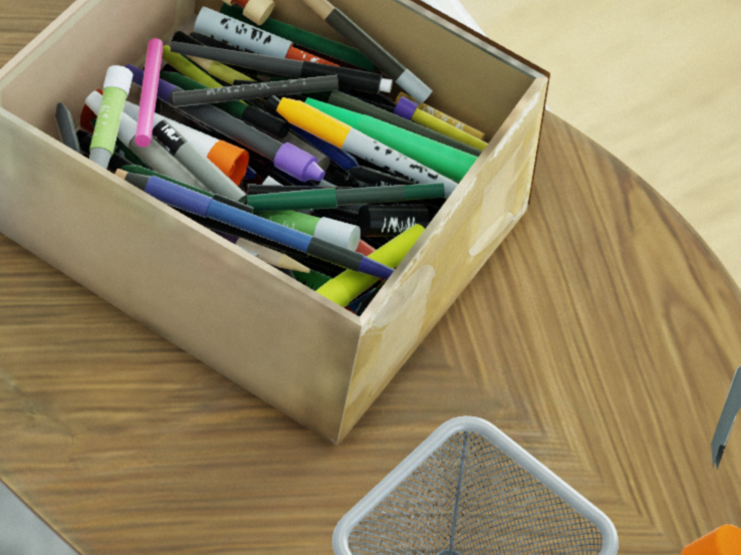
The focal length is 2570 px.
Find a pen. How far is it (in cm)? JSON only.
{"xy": [277, 200], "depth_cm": 134.8}
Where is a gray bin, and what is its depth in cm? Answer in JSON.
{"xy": [548, 482], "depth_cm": 113.9}
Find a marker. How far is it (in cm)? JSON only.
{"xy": [104, 150], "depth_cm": 135.2}
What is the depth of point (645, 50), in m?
2.86
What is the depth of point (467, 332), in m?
1.38
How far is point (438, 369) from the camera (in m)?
1.36
